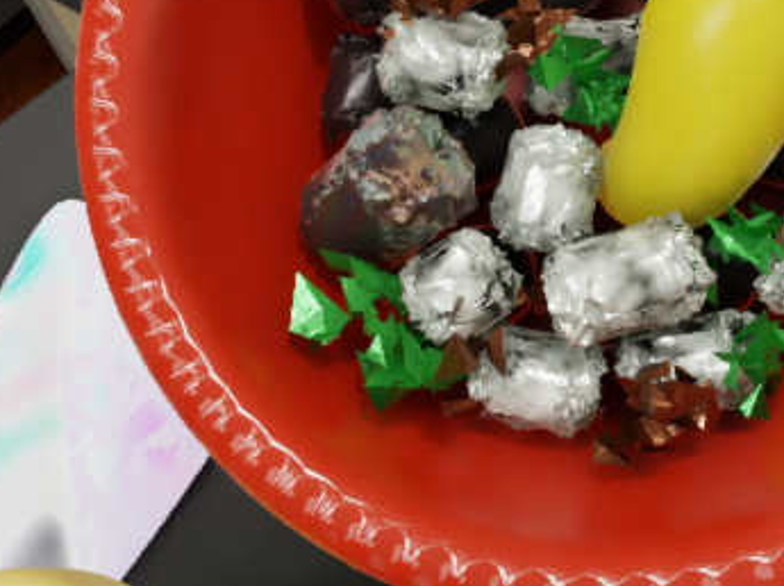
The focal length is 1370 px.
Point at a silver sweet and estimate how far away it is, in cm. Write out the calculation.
Position in the image: (646, 255)
Edge pixels: (548, 303), (704, 258)
Span in pixels = √((704 − 548)² + (303 − 258)²) = 162 px
True span ≈ 2.7 cm
Depth = focal length × true span ÷ span in pixels = 1370 × 2.7 ÷ 162 = 22.8 cm
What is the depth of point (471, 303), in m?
0.234
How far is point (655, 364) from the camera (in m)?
0.229
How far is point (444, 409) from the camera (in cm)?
24.4
